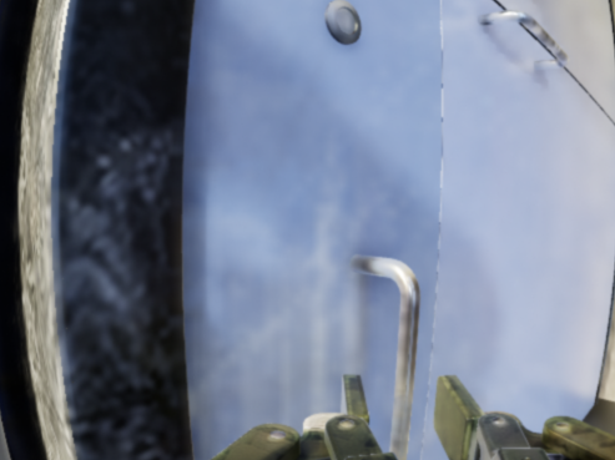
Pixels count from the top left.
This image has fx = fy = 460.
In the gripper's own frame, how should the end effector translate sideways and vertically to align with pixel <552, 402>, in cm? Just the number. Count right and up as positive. [+23.1, -14.1]
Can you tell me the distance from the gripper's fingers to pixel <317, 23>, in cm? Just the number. 15.3
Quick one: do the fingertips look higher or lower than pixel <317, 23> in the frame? lower
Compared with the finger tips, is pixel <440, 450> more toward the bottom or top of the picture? bottom
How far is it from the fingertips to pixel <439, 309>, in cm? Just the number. 10.1
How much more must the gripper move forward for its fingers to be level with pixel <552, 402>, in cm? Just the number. 27.1
